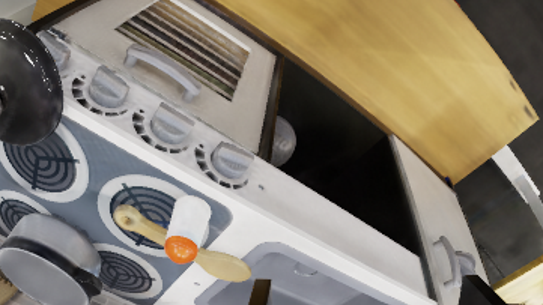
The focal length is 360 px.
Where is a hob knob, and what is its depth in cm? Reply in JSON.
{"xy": [226, 164], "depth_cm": 33.6}
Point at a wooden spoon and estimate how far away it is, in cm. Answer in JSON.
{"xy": [232, 269], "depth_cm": 36.7}
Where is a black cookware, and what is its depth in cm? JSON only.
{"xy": [24, 80], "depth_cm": 20.1}
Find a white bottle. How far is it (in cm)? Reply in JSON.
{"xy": [193, 232], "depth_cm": 28.3}
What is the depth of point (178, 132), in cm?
31.7
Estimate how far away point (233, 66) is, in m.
0.52
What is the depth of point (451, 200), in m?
0.82
